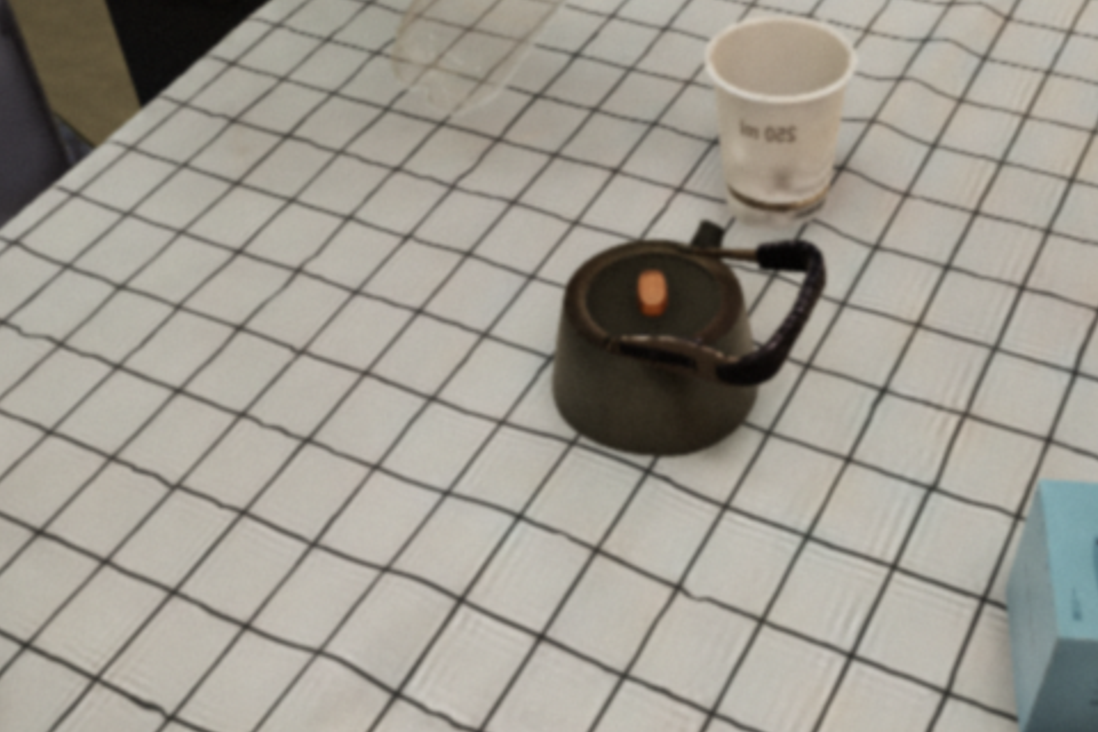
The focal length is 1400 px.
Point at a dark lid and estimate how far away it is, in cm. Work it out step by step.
Pixel: (694, 300)
Edge pixels: (585, 298), (720, 298)
Apparent span = 720 - 585 = 135 px
True span ~ 6.0 cm
Distance from the camera = focal length * true span / apparent span = 1400 * 6.0 / 135 = 62.2 cm
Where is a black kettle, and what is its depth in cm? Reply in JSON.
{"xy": [621, 392], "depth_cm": 60.2}
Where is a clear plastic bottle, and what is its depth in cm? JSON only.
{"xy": [449, 17], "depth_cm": 69.5}
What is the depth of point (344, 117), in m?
0.820
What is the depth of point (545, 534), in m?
0.593
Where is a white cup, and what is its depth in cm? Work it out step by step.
Pixel: (801, 110)
Edge pixels: (773, 16), (806, 221)
Apparent span = sqrt((806 - 773)**2 + (221 - 16)**2) = 208 px
True span ~ 10.5 cm
Distance from the camera = focal length * true span / apparent span = 1400 * 10.5 / 208 = 70.7 cm
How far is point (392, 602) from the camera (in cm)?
57.0
